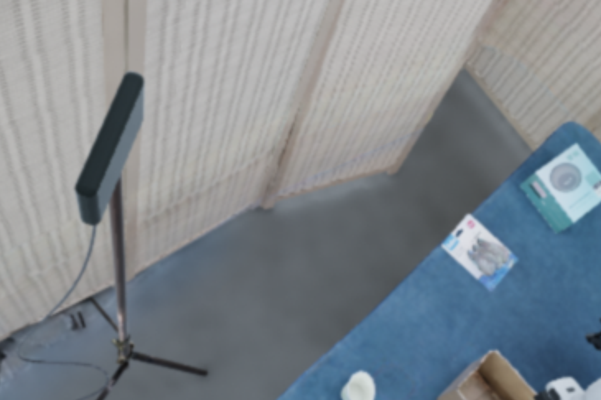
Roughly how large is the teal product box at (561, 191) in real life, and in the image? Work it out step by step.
Real size ≈ 18.6 cm
Endpoints: (538, 209), (594, 166)
Apparent size = √((594 − 538)² + (209 − 166)²) = 71 px
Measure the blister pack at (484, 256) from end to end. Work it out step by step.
Real size ≈ 17.4 cm
Endpoints: (454, 229), (505, 275)
Apparent size = √((505 − 454)² + (275 − 229)²) = 69 px
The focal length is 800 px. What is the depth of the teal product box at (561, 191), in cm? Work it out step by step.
Distance = focal length × real size ÷ apparent size = 800 × 18.6 ÷ 71 = 209.6 cm
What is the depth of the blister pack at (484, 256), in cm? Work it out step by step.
Distance = focal length × real size ÷ apparent size = 800 × 17.4 ÷ 69 = 201.7 cm
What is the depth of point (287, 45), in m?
1.652
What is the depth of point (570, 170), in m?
2.107
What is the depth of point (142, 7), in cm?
118.1
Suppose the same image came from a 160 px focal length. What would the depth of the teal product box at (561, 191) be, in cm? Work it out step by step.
Distance = focal length × real size ÷ apparent size = 160 × 18.6 ÷ 71 = 41.9 cm
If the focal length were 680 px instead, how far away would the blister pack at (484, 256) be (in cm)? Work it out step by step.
Distance = focal length × real size ÷ apparent size = 680 × 17.4 ÷ 69 = 171.5 cm
